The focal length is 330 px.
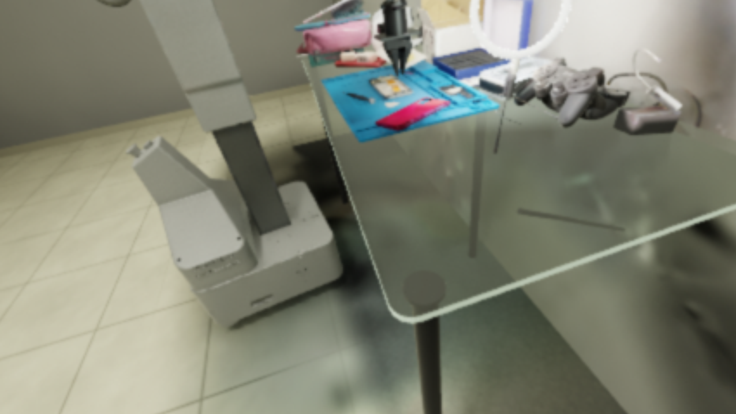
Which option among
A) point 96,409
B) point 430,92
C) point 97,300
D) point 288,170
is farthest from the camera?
point 288,170

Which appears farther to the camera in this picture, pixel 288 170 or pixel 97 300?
pixel 288 170

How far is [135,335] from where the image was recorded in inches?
51.45

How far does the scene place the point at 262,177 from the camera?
3.862ft

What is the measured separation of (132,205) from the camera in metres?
2.126

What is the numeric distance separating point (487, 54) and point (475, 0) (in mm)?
423

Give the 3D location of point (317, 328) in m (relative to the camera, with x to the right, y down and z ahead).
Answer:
(-0.178, 0.441, 1.198)

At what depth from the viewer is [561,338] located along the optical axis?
101.6cm

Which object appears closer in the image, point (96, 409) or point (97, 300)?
point (96, 409)

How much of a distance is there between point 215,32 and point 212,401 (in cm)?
107.0

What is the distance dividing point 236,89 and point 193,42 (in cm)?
14.5

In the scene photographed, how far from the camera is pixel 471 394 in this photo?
0.931 m

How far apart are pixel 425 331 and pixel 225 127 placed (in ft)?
2.953

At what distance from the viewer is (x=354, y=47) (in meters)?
1.147

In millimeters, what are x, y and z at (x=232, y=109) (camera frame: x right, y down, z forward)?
(-393, -282, 1016)

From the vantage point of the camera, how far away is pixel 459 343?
1060 mm

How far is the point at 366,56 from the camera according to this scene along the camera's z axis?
41.69 inches
